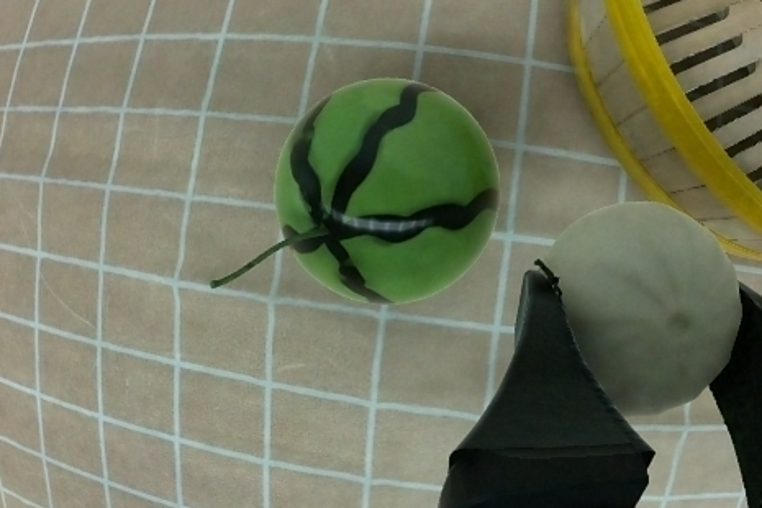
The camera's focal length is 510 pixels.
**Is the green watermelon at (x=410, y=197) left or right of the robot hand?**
left

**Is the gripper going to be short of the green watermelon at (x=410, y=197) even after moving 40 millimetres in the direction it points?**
no

